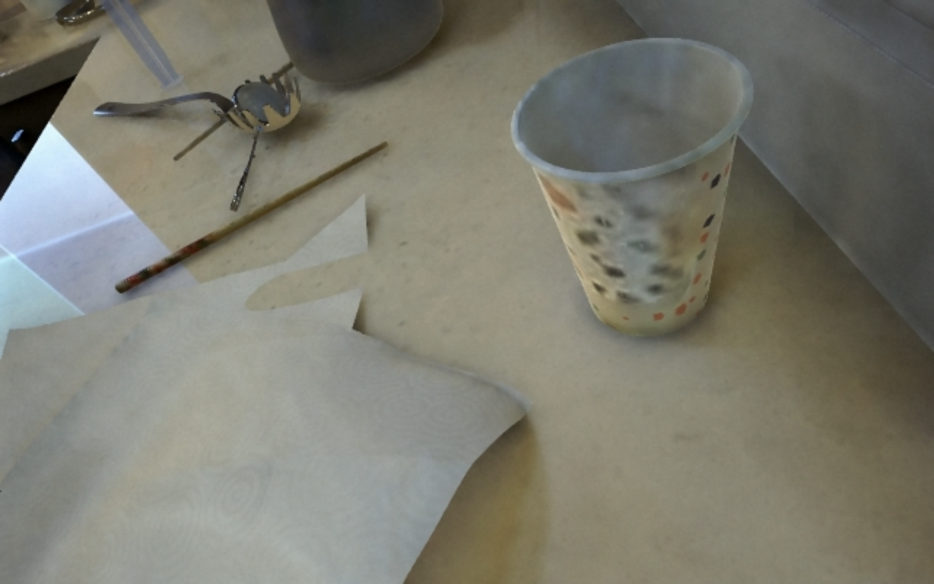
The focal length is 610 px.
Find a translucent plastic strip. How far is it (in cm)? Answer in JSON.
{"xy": [167, 75], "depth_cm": 68.4}
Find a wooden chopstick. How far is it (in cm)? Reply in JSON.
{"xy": [251, 216], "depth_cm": 45.6}
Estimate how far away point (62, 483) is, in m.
0.334
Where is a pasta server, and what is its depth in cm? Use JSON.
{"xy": [292, 107], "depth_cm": 50.8}
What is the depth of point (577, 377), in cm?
29.1
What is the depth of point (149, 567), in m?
0.260
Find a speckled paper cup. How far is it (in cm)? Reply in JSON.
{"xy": [629, 121], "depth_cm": 28.0}
